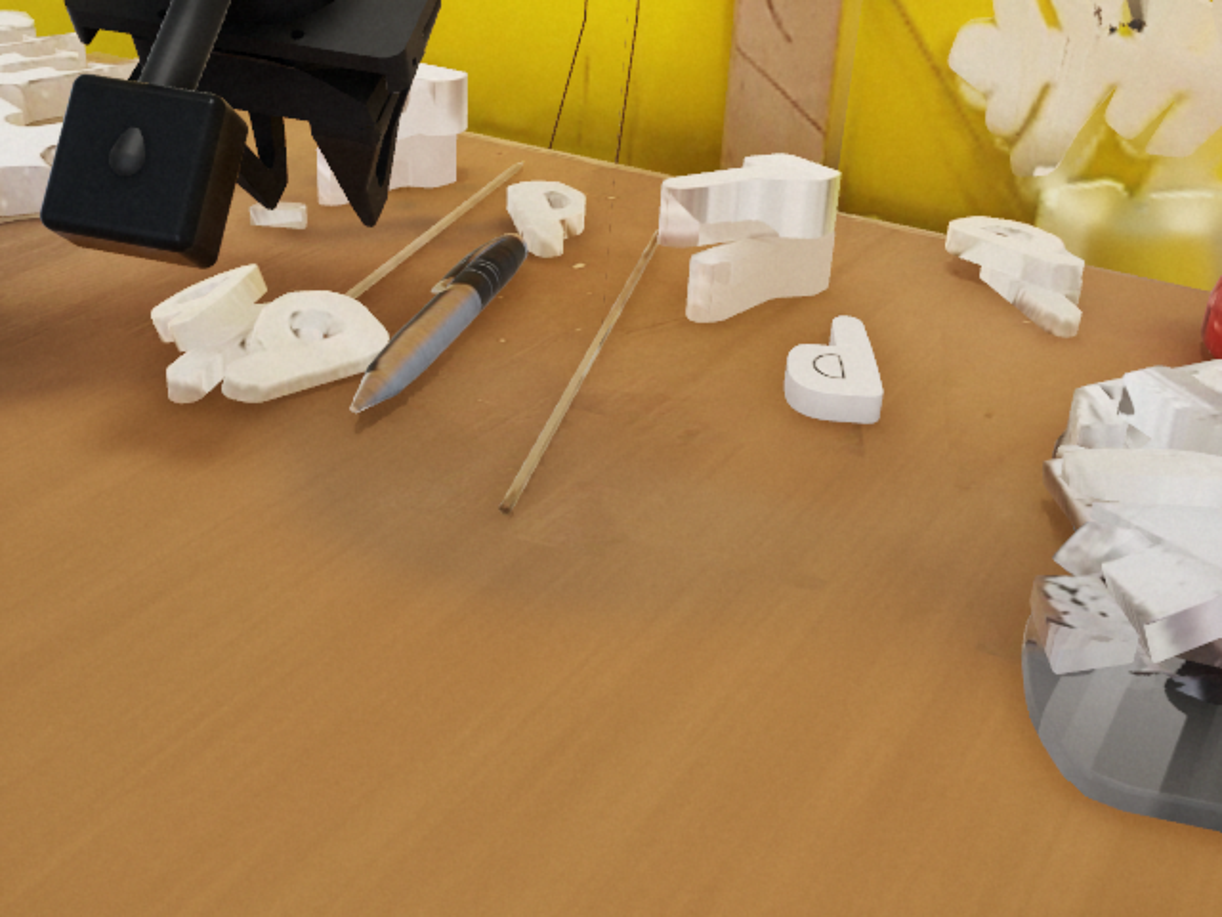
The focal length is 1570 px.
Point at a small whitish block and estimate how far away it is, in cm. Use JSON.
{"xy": [294, 218], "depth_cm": 60.2}
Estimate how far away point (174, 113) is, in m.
0.396
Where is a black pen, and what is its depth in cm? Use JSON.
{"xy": [398, 358], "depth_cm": 47.4}
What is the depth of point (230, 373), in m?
0.463
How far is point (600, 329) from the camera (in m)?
0.527
